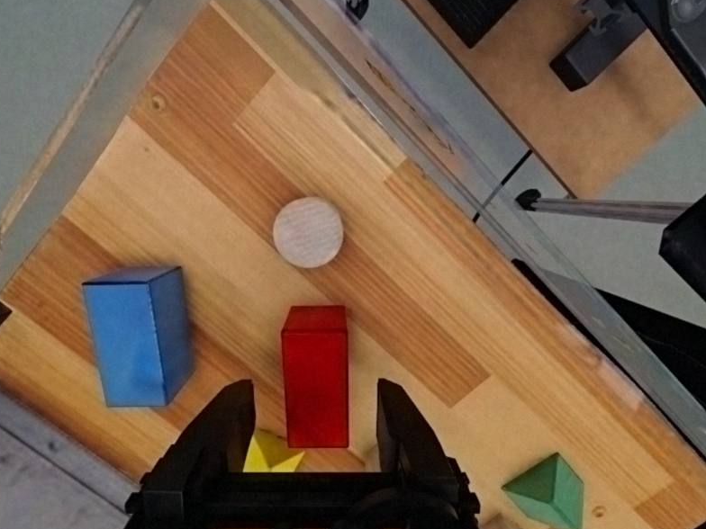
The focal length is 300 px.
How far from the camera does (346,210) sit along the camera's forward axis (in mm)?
144

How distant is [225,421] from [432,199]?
0.13 meters

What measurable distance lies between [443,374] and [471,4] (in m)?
0.46

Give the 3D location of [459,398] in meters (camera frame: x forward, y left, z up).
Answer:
(0.174, -0.058, -0.074)

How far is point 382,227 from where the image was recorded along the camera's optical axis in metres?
0.15

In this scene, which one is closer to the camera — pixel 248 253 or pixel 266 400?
pixel 248 253

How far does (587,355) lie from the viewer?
17.3 cm

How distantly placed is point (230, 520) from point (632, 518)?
0.825ft

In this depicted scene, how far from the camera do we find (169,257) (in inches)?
5.66

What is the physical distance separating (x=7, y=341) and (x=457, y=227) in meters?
0.25

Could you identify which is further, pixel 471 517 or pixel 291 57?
pixel 291 57

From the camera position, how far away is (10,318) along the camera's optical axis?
14.6 centimetres

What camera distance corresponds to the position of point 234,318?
0.506 feet

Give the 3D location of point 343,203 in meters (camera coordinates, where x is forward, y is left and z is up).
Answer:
(0.143, 0.006, 0.030)

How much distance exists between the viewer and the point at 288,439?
139 mm

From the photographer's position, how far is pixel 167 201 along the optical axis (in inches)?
5.40

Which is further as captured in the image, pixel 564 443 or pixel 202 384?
pixel 564 443
